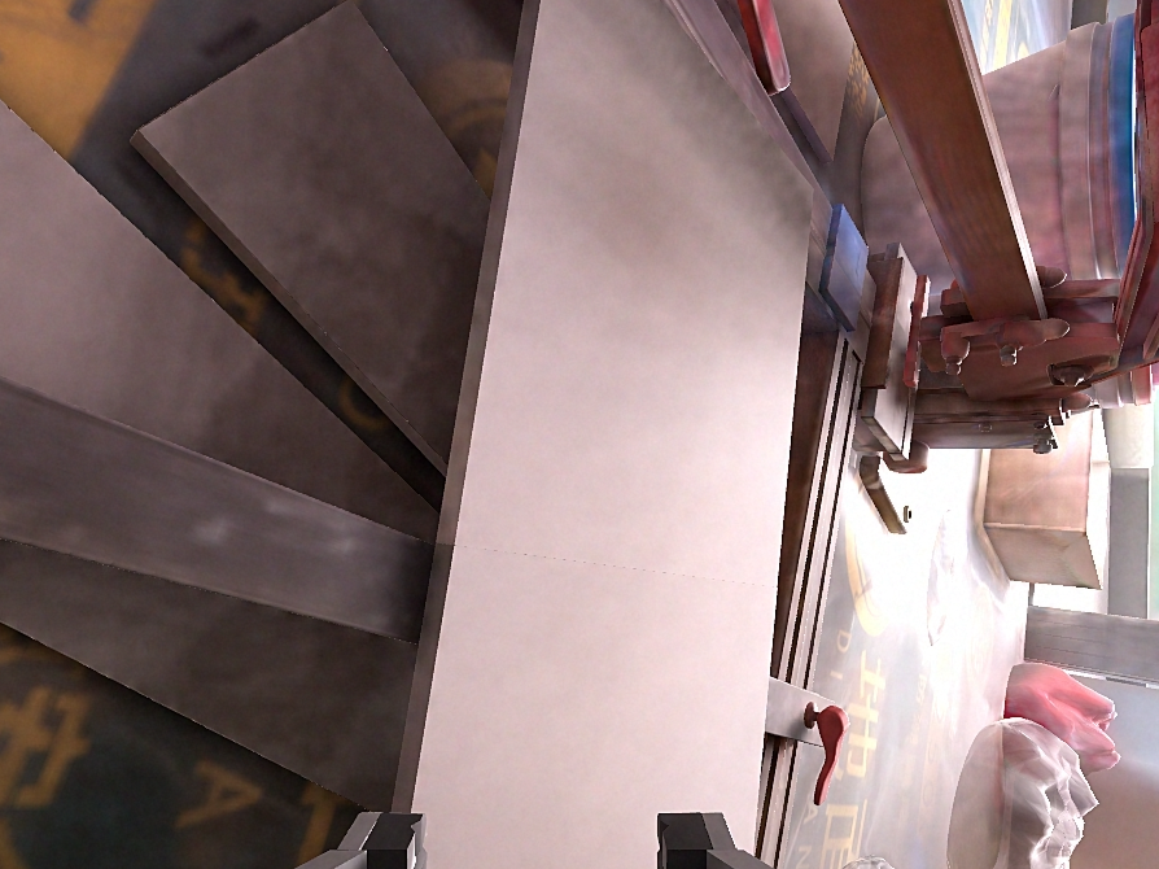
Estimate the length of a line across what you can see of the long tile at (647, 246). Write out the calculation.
Actual size ≈ 23.6 cm
Opposite edges: (606, 565), (677, 22)
Size in pixels = √((677 − 606)² + (565 − 22)²) = 548 px
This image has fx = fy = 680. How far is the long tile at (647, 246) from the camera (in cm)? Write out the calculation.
Depth = focal length × actual size / size in pixels = 680 × 23.6 / 548 = 29.3 cm
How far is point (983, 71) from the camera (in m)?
1.00
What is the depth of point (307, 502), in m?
0.18
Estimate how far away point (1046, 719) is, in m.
1.09
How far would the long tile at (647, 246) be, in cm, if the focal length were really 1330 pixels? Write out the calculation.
Depth = focal length × actual size / size in pixels = 1330 × 23.6 / 548 = 57.3 cm
